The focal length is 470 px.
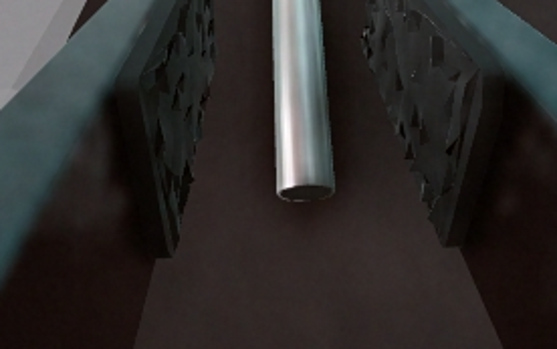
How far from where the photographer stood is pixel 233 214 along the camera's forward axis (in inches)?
3.97

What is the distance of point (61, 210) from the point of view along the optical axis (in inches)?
1.22

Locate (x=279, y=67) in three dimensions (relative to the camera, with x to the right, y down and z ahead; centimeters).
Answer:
(0.0, -2.4, 10.0)

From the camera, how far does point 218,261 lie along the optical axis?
98 mm

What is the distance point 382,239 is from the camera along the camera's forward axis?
0.099 m

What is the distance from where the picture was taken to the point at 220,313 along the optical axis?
95 mm

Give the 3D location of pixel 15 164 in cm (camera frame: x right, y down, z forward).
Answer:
(-1.6, -0.1, 3.0)

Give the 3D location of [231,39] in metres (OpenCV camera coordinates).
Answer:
(-0.012, -0.034, 0.114)

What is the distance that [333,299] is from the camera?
0.095m

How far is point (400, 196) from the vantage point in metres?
0.101

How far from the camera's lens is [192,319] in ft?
0.311

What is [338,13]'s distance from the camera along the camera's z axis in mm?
116

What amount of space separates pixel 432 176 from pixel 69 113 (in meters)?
0.039

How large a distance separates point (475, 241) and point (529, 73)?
0.75 inches
